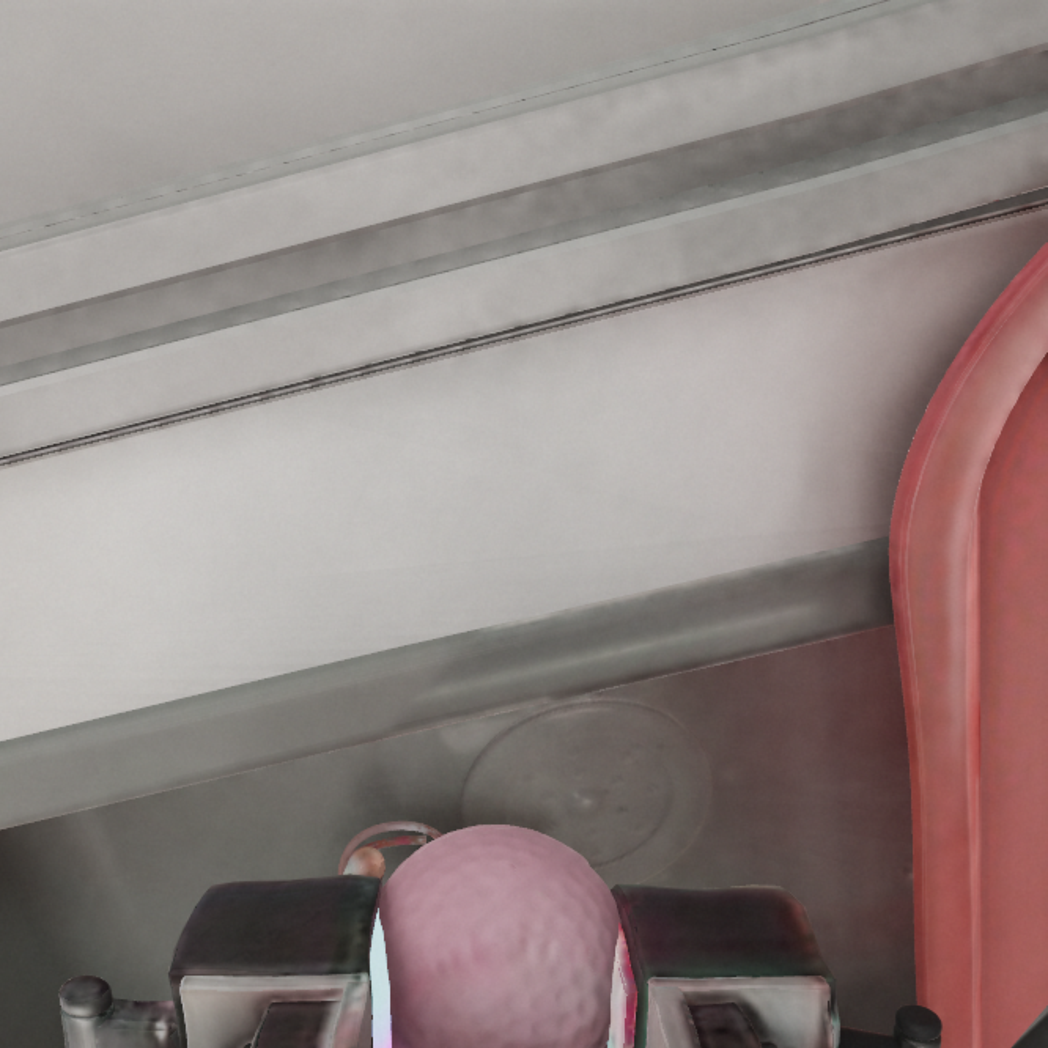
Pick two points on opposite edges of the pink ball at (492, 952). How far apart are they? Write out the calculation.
Real span ≈ 3.3 cm
Edges: (385, 950), (615, 955)
Span in pixels = √((615 - 385)² + (955 - 950)²) = 230 px
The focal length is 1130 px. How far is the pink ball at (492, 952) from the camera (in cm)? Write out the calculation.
Depth = focal length · real span / span in pixels = 1130 · 3.3 / 230 = 16.2 cm
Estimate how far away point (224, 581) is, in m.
0.175
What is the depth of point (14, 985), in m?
0.254
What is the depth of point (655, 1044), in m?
0.145
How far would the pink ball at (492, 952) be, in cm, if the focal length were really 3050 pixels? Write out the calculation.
Depth = focal length · real span / span in pixels = 3050 · 3.3 / 230 = 43.8 cm
